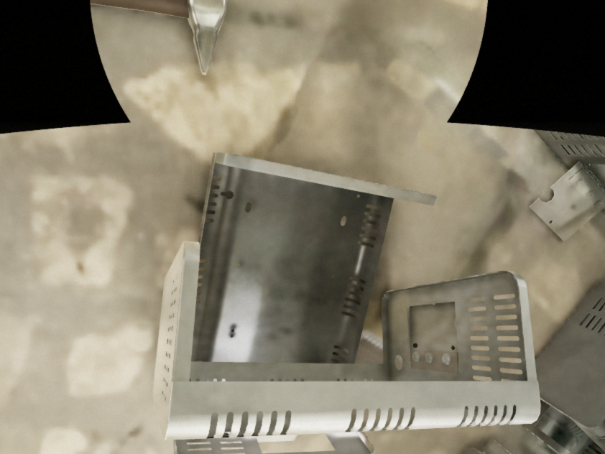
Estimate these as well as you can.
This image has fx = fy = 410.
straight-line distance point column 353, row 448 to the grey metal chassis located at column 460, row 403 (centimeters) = 17
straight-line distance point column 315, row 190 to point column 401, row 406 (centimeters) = 24
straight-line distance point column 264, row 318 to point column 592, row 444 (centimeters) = 60
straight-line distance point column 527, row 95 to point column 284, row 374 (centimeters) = 43
